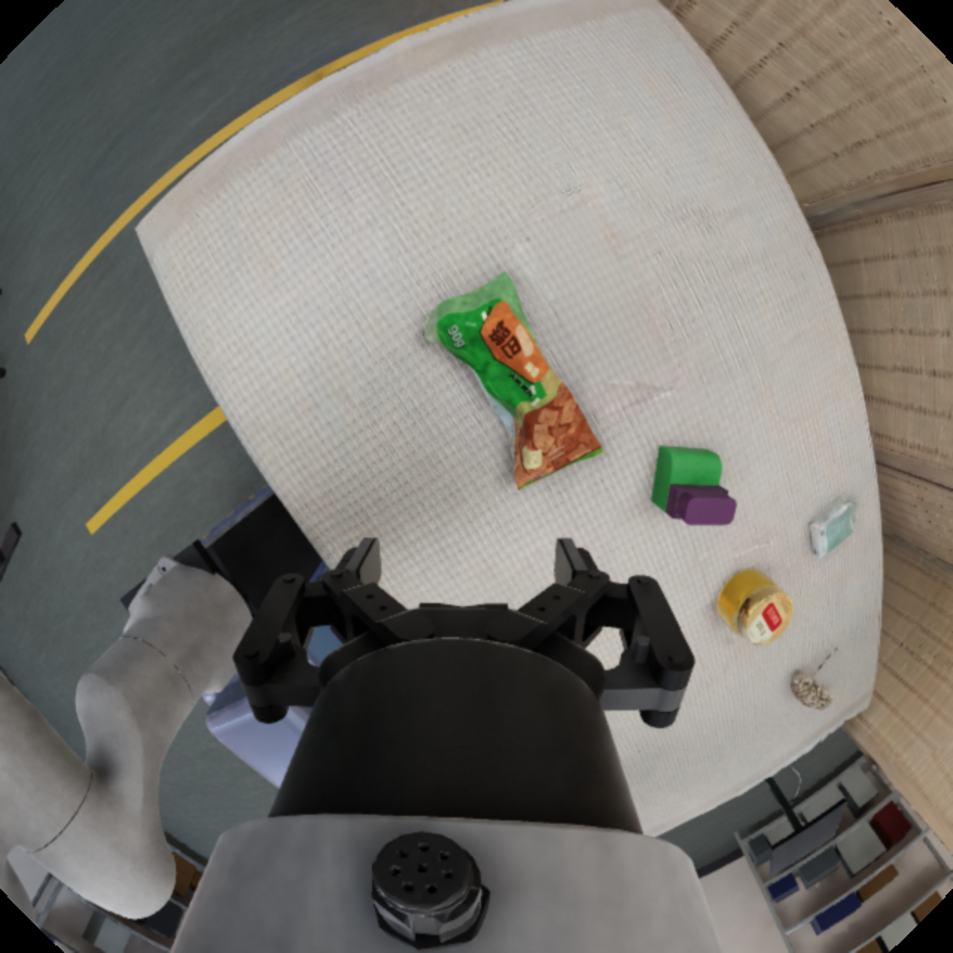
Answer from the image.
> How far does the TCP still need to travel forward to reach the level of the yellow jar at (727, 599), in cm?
~21.5 centimetres
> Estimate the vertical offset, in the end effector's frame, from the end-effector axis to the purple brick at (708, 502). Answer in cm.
Down by 3.0 centimetres
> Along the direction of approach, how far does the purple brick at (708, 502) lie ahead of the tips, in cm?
~15.8 centimetres
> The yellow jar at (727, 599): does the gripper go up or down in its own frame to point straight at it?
Down
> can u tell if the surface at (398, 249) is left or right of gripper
Left
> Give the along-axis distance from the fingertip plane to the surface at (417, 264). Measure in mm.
~227 millimetres
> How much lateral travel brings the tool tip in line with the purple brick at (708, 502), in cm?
Right by 22.5 centimetres
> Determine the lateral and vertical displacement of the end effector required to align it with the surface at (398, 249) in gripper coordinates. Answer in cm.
Left by 7.1 centimetres, up by 20.6 centimetres
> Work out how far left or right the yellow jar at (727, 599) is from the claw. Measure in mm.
Right by 319 millimetres
